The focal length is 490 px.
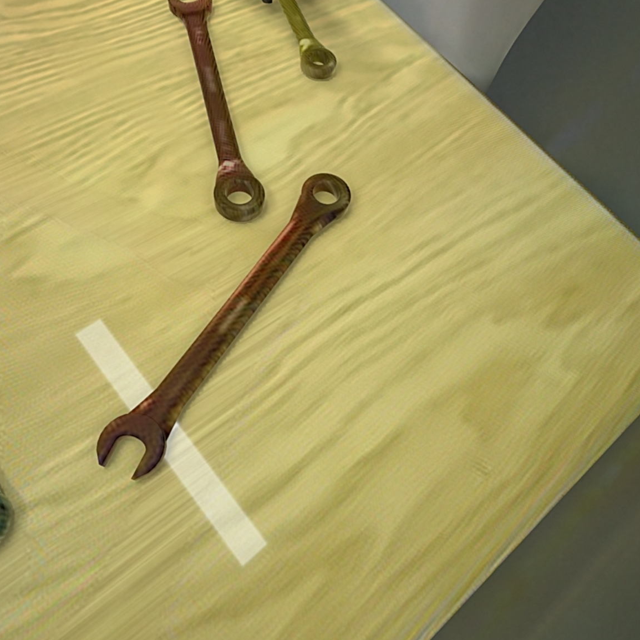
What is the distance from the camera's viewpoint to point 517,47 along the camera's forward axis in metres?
0.402

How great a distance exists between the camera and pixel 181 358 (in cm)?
21.8

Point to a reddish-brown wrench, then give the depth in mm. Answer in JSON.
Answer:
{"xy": [143, 418], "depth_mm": 205}

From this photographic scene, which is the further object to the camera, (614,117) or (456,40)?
(614,117)

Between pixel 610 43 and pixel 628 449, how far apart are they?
10.67 inches

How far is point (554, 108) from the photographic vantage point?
39.3cm

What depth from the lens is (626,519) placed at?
208 millimetres

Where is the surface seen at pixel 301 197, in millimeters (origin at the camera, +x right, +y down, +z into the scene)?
(-10, -66, 259)

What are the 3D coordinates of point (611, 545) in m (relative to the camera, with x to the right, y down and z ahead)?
(0.112, 0.087, 0.189)

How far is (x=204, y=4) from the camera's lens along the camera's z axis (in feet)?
1.015

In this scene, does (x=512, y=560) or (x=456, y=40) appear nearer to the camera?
(x=512, y=560)

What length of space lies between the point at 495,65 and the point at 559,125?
11.3 cm

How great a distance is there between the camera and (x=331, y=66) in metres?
0.301

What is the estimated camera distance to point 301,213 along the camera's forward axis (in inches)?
10.01

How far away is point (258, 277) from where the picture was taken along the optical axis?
0.781 feet

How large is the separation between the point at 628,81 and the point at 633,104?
0.016 metres

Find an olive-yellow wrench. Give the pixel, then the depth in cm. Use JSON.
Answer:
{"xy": [289, 4], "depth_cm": 32.2}

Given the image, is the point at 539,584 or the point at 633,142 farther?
the point at 633,142

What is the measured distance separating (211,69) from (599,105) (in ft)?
0.925
